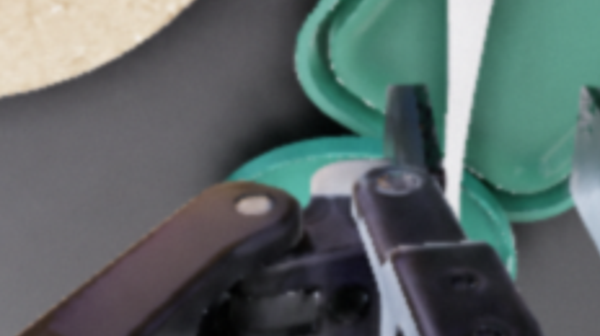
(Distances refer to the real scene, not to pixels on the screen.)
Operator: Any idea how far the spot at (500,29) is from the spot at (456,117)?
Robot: Around 0.025 meters
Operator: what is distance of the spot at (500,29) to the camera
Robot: Around 0.223 meters
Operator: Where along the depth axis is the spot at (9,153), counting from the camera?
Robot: Around 0.255 meters
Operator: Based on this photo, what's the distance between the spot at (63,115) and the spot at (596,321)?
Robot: Around 0.169 meters
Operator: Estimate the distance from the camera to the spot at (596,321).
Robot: Around 0.289 meters
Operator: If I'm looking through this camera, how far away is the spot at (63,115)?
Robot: Around 0.247 meters
